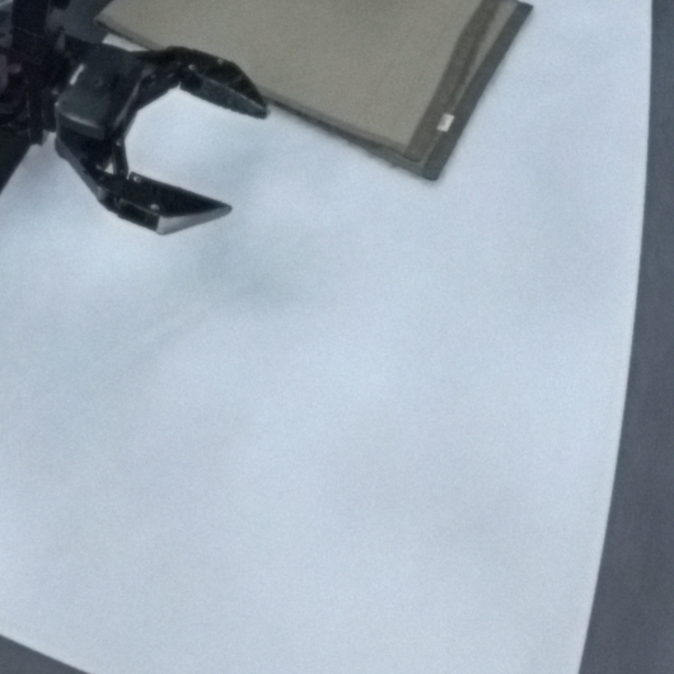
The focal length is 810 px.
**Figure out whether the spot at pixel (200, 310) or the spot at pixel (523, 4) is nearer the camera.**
The spot at pixel (200, 310).

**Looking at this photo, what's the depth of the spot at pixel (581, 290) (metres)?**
0.743 m.

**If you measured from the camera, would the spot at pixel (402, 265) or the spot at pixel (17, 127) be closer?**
The spot at pixel (17, 127).

